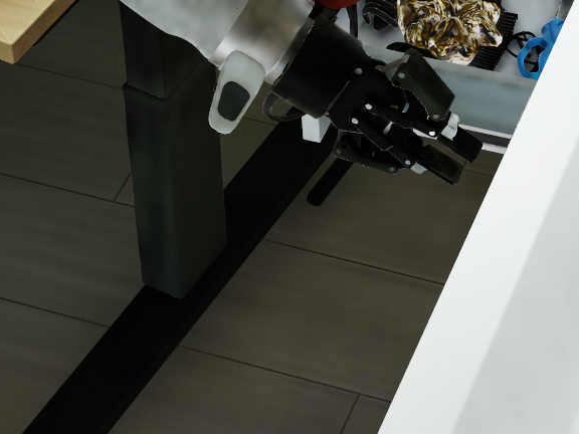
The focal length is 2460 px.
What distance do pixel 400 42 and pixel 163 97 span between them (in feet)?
1.290

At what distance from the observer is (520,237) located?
1.858 metres

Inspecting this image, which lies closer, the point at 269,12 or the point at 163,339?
the point at 269,12

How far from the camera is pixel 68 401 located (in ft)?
9.133

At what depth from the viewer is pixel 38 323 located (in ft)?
9.830

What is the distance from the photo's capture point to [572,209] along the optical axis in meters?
1.911

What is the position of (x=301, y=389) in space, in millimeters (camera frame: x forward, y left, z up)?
(2907, -14, -204)

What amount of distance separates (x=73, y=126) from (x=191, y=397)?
0.498 m

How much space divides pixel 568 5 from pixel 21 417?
880 millimetres

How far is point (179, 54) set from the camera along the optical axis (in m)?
2.647

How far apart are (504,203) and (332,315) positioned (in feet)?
3.657

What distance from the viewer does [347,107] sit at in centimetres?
203.8

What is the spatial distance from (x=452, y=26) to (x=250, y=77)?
1.236ft

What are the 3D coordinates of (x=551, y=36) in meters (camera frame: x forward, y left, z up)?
(2.378, -0.253, 0.174)

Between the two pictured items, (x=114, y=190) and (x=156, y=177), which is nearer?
(x=156, y=177)

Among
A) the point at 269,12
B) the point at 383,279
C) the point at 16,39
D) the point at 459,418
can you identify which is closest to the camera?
the point at 459,418

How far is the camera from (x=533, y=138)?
193.2cm

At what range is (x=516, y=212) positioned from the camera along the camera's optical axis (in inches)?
73.88

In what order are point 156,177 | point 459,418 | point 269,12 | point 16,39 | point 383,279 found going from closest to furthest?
point 459,418 < point 269,12 < point 16,39 < point 156,177 < point 383,279

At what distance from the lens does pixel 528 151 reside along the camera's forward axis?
6.306 feet

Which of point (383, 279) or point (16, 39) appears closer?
point (16, 39)

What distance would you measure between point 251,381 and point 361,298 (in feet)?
0.601

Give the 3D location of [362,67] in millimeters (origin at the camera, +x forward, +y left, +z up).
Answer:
(2003, -59, 122)
